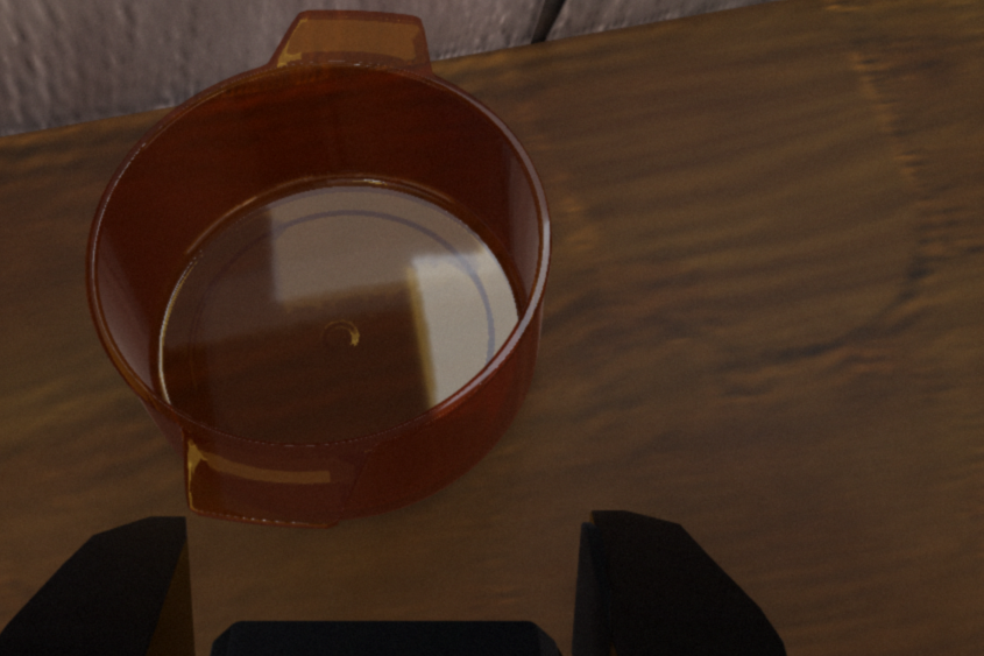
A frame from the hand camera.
> What is the remaining forward travel for the fingers to reach the reddish-brown pot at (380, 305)?
About 10.3 centimetres.
> Does aligning the hand with the point at (914, 542) involve moving right?
Yep.
> What's the left-right and up-down distance between where the gripper is pointing and the point at (716, 261)?
6.9 centimetres right / 0.2 centimetres up.
